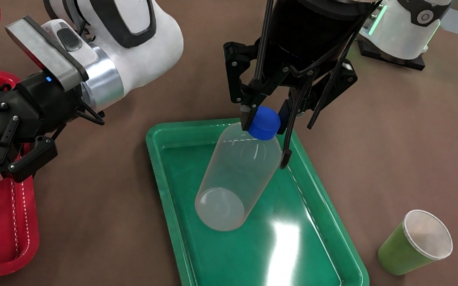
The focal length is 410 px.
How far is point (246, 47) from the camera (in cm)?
38.0
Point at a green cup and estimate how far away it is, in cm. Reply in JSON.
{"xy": [396, 254], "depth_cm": 58.6}
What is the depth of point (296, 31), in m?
0.335
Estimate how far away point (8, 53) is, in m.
0.700
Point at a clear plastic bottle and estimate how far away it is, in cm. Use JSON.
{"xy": [234, 177], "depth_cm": 48.4}
